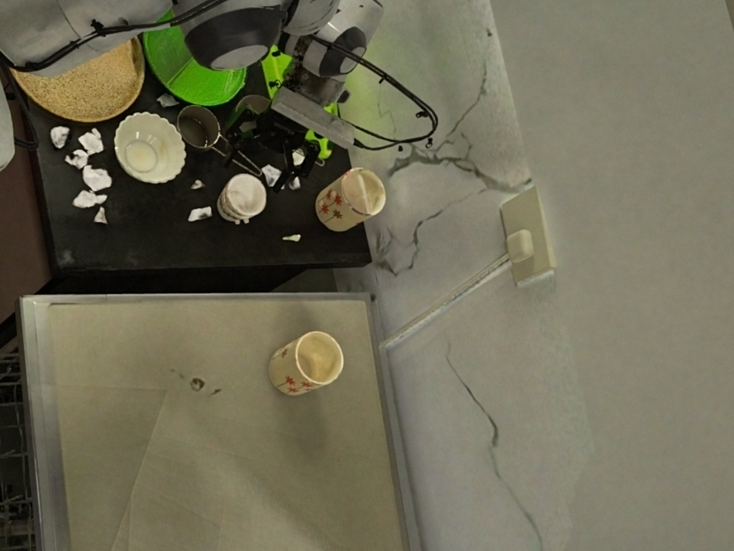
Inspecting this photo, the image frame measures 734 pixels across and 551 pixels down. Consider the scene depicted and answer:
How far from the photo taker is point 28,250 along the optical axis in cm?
192.1

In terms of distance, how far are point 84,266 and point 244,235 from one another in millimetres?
278

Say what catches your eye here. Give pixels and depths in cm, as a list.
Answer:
- small floral cup [244, 189]: 195.9 cm
- white scalloped bowl [151, 161]: 191.8 cm
- small measuring cup [188, 125]: 197.8 cm
- tall floral cup [335, 208]: 201.1 cm

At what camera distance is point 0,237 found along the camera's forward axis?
202.7 centimetres

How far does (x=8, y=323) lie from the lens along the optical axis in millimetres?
2066

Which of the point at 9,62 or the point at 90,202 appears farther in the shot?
the point at 90,202

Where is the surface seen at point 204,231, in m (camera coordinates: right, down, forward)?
(-0.257, -0.070, 1.938)

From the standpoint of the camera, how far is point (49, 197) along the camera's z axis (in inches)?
71.49

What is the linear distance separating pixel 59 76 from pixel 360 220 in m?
0.527

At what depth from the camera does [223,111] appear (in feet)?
6.632

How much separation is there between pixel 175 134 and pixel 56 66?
1.841ft

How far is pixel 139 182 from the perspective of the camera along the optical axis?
1902 millimetres

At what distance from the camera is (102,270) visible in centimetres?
182.9

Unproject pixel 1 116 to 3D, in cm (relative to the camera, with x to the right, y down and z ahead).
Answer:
(-41.4, -18.0, 138.9)

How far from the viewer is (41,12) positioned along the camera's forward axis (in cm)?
131.0

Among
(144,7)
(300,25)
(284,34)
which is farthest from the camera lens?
(284,34)

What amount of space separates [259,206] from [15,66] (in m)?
0.637

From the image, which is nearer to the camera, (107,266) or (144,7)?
(144,7)
